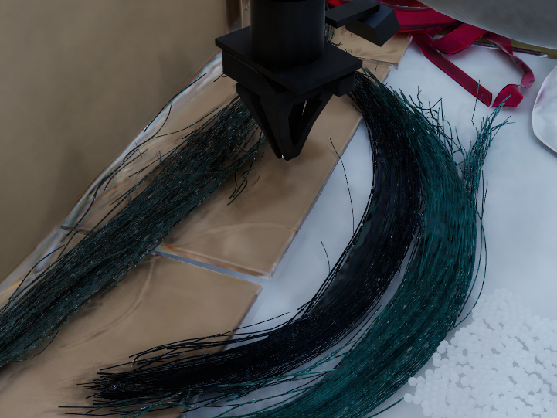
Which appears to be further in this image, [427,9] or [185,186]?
[427,9]

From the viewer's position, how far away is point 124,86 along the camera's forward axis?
0.80 metres

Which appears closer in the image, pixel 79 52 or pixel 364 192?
pixel 79 52

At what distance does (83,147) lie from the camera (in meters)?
0.75

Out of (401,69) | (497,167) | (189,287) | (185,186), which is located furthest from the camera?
(401,69)

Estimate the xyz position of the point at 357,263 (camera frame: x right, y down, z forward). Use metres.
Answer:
(0.058, 0.040, 0.700)

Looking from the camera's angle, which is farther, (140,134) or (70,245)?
(140,134)

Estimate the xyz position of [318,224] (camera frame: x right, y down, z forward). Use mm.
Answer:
(32, 12, 752)

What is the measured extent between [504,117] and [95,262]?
0.42m

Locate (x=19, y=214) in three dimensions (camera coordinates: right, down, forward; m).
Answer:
(-0.185, 0.004, 0.685)

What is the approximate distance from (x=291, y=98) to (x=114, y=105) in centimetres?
15.5

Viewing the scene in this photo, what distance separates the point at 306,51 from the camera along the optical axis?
718 millimetres

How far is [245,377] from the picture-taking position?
0.60 meters

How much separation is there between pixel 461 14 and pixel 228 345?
0.919 ft

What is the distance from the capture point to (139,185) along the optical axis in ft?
2.56

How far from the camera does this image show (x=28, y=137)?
0.68 metres

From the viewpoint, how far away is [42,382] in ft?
1.98

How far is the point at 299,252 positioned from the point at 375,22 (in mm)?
200

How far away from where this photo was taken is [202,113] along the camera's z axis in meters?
0.88

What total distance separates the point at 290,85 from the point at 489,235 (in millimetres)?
196

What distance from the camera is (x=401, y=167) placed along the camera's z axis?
2.618 feet

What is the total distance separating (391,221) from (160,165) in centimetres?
19.9

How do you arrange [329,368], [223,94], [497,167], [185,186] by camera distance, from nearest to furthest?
[329,368]
[185,186]
[497,167]
[223,94]
